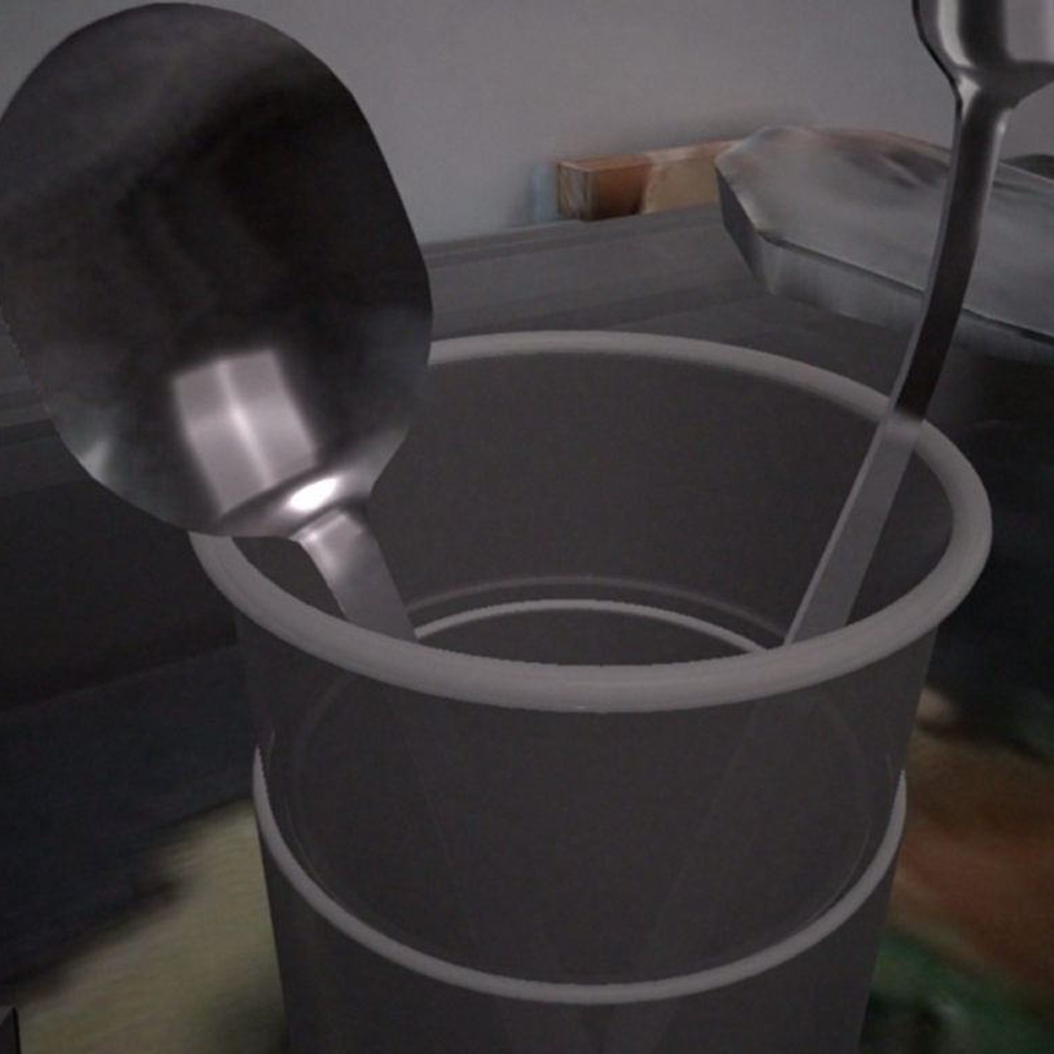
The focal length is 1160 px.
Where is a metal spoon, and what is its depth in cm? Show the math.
Location: (206, 140)
Edges: (105, 15), (347, 620)
Span in pixels = sqrt((347 - 105)**2 + (620 - 15)**2) = 652 px
Real span ~ 5.1 cm
Depth = focal length * real span / span in pixels = 1160 * 5.1 / 652 = 9.1 cm
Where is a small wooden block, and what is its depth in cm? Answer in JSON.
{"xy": [697, 181], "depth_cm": 68.5}
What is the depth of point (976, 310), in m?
0.462
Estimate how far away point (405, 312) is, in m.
0.099
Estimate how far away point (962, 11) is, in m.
0.118
